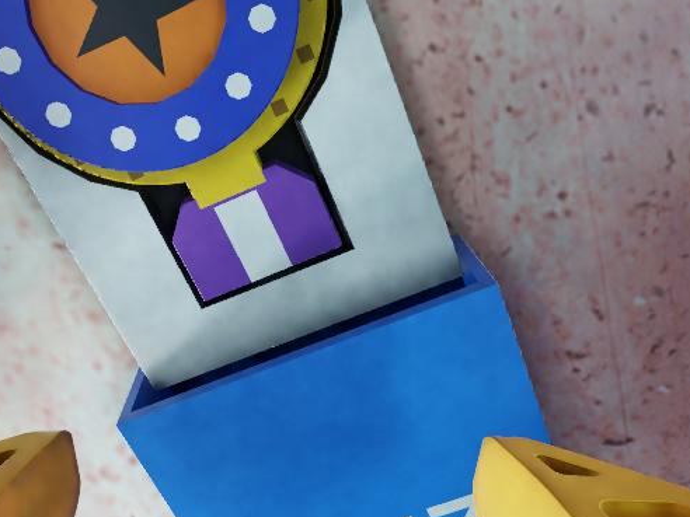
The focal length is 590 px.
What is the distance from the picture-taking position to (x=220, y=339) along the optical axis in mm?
138

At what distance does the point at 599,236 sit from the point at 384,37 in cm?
7.2

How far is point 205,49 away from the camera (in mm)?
105

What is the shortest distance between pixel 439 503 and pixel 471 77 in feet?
0.319

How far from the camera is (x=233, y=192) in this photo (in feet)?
0.406

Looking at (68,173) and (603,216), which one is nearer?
(68,173)

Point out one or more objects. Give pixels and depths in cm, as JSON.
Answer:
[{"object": "bezel", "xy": [188, 128], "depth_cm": 10.7}]

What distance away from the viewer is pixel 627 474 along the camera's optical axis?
83 millimetres

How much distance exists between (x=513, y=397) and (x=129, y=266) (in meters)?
0.088

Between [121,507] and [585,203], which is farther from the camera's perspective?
[121,507]

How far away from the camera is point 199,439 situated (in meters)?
0.129

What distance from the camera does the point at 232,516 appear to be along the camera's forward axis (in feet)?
0.453

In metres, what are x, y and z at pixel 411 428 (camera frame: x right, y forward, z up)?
(0.014, 0.133, -0.037)

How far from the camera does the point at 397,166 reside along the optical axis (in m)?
0.126

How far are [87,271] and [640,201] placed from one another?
130mm

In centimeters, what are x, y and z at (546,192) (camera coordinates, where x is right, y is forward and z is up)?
(4.7, 14.5, 1.6)

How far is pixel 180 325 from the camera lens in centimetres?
13.6

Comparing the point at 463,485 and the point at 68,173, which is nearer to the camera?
the point at 68,173
